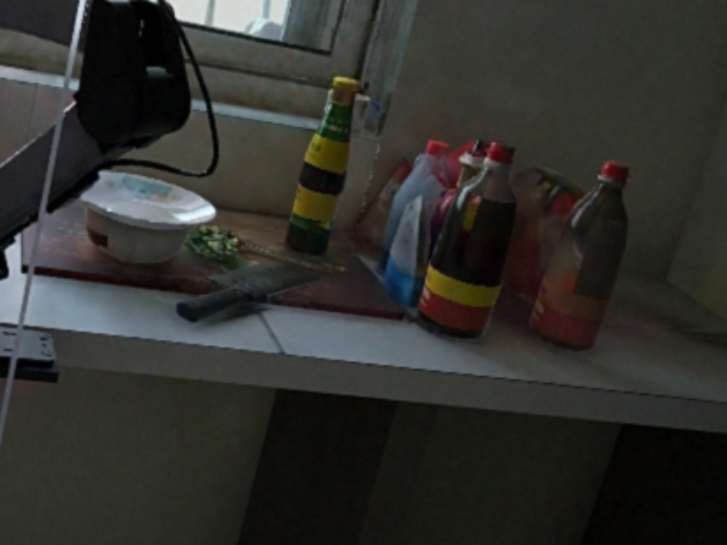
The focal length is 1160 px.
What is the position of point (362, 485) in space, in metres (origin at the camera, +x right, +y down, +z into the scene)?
(-0.003, 0.295, 1.646)

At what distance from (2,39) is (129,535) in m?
0.887

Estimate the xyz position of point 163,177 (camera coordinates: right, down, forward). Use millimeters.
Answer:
(-317, -150, 1815)

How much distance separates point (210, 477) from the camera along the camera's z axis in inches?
80.76

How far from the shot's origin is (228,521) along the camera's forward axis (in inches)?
82.58

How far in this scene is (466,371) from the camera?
1505mm

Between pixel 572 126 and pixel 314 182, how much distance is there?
0.544 m

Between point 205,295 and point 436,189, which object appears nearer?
point 205,295

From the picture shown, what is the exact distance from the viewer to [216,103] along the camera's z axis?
1876 mm

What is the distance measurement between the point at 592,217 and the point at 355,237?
45.0cm

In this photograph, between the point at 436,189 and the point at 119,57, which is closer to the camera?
the point at 119,57

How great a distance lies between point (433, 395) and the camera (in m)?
1.490

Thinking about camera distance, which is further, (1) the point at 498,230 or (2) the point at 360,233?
(2) the point at 360,233

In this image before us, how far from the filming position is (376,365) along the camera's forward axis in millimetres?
1447

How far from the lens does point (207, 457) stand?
2.034m

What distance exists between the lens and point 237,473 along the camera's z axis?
2.066 metres

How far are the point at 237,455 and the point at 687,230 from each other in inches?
35.66
